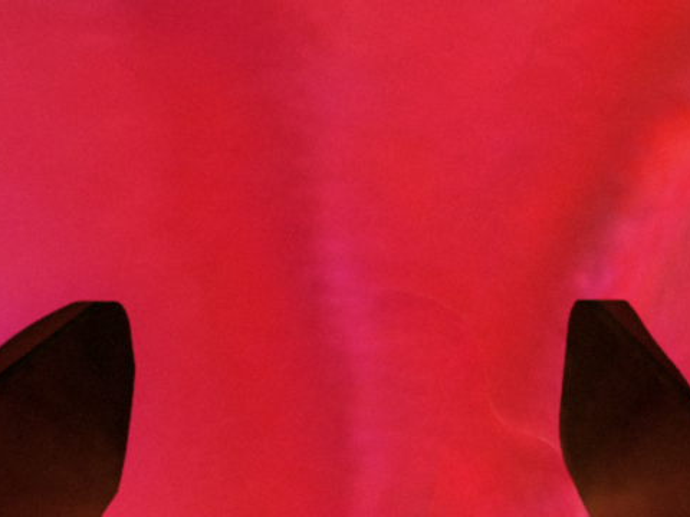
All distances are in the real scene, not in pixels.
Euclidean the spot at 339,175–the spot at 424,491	0.050 m.
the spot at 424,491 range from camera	0.093 m.
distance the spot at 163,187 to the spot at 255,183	0.012 m.
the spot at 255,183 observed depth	0.083 m.
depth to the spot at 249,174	0.082 m.
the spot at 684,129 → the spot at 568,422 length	0.036 m.
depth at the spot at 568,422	0.073 m.
